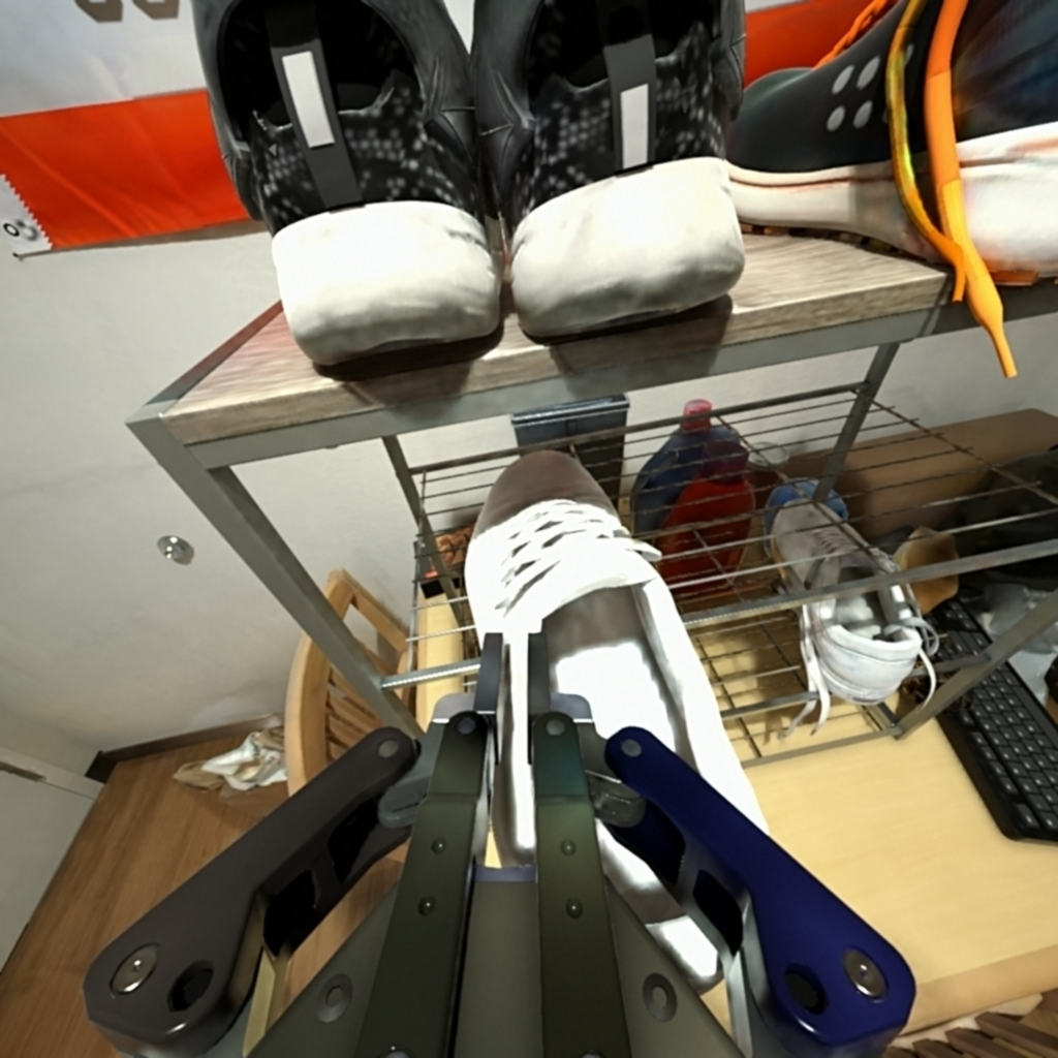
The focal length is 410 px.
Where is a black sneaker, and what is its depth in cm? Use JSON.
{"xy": [627, 82], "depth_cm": 10.3}
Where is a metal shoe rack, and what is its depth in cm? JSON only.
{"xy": [193, 430], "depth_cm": 15.2}
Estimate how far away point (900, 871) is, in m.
0.49
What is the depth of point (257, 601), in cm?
111.2
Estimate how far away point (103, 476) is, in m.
0.82
